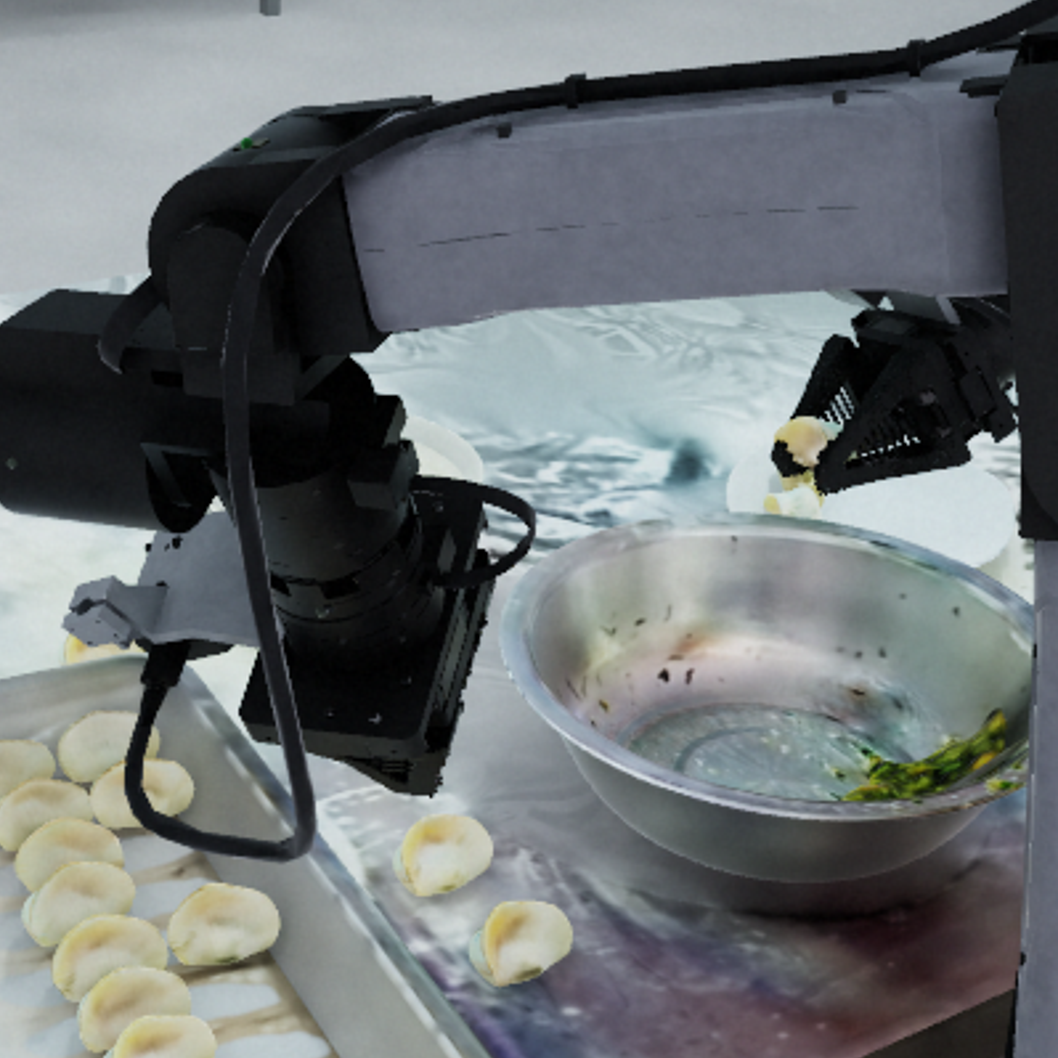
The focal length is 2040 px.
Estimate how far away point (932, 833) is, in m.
0.950
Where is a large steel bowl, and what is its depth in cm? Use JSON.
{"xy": [770, 701], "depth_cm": 113.1}
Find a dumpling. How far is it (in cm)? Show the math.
Pixel: (250, 926)
Edges: (169, 924), (280, 924)
Apparent size = 280 - 169 = 111 px
Real size ≈ 5.0 cm
Distance = focal length · real size / apparent size = 2040 · 5.0 / 111 = 91.9 cm
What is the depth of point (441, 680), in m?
0.689
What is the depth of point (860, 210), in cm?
52.6
